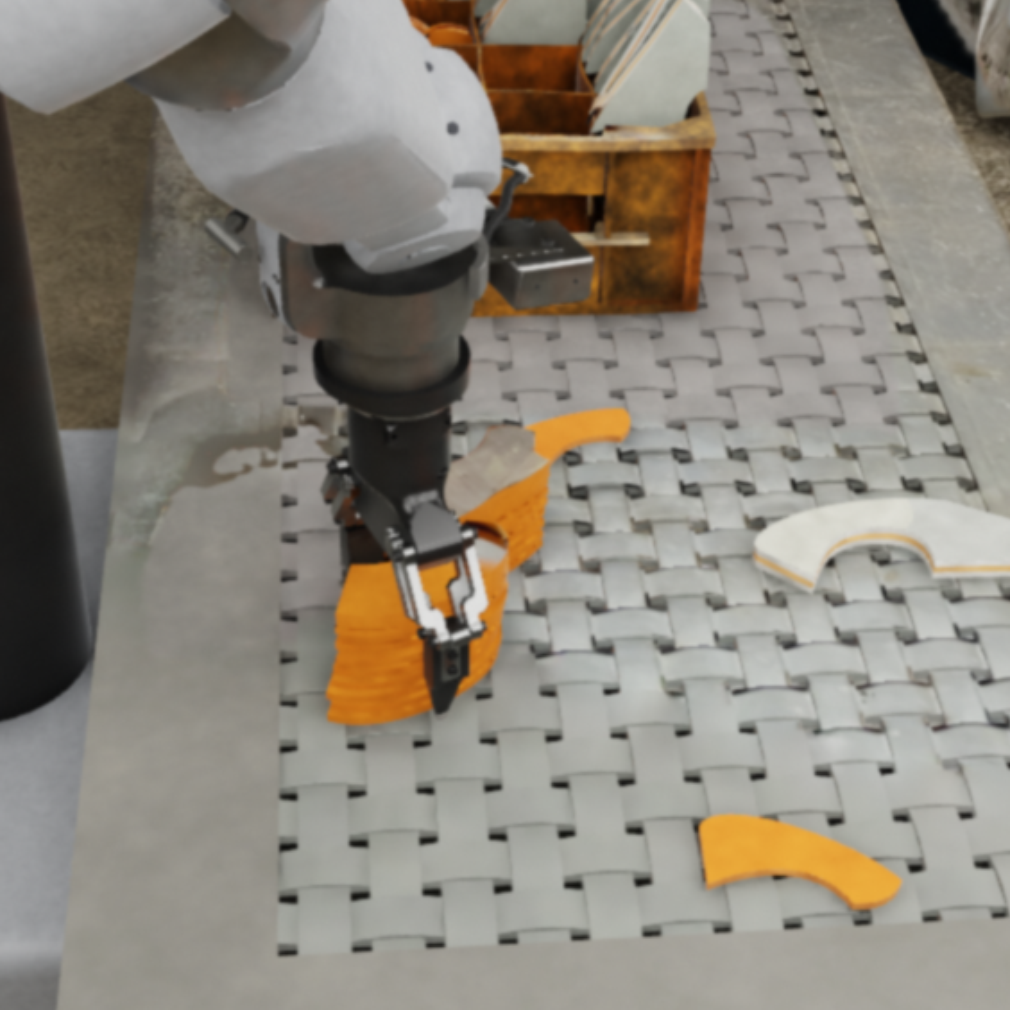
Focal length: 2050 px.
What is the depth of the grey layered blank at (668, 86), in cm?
133.8
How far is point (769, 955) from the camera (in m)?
0.953
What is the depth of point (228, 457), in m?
1.210
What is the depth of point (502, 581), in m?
1.089
